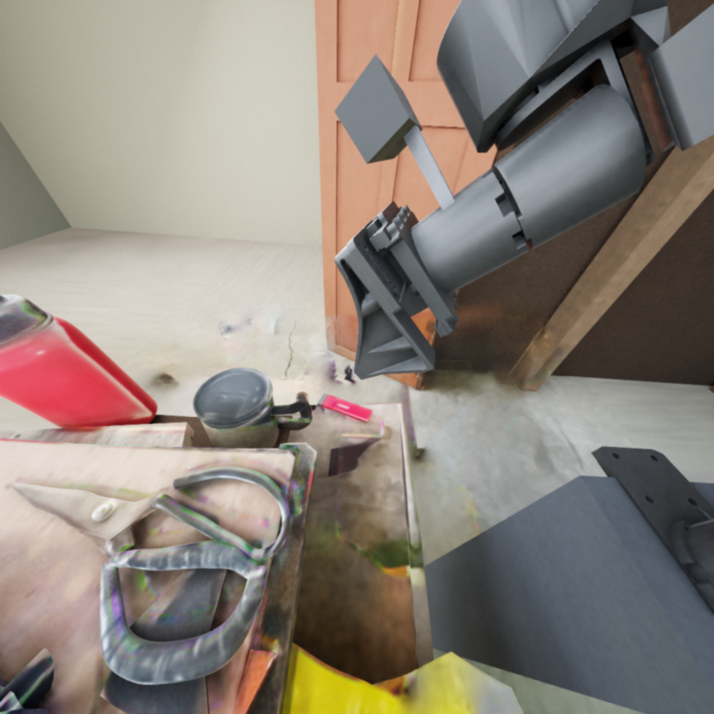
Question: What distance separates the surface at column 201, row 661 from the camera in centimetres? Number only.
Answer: 12.5

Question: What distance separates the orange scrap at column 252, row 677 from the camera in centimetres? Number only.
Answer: 13.5

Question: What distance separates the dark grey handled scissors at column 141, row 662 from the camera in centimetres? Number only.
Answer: 12.4

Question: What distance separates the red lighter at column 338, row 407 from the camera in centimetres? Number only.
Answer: 43.6

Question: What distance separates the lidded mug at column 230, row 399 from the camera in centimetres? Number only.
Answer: 31.2

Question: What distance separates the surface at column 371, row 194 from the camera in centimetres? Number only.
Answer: 83.0

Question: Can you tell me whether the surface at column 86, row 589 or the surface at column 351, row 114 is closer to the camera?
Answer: surface at column 351, row 114

